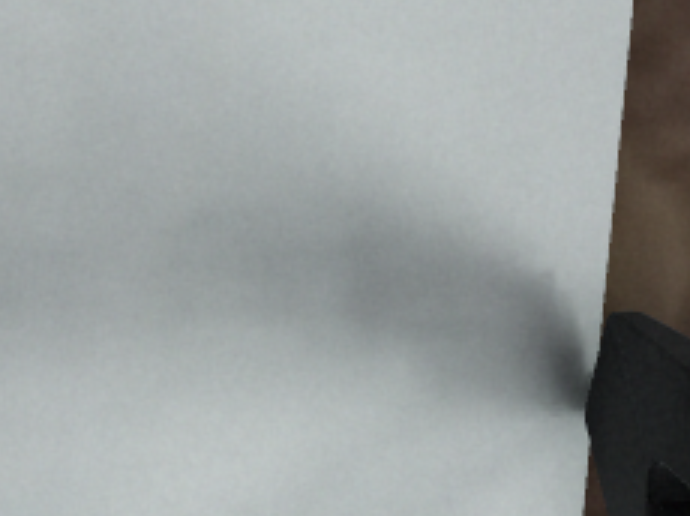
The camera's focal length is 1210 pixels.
1. Depth to the spot at (262, 265), please. [centimeters] Just the number.
11.5
2. Checking: how far is the spot at (379, 244) from my camera right now, in centimeters? Just the number.
11.6
3. From where this photo was taken, how far away is the spot at (397, 97), in centimeters? Just the number.
11.2
4. Find the distance between the spot at (262, 265) and the spot at (379, 244). [centimeters] Just the number.
1.1
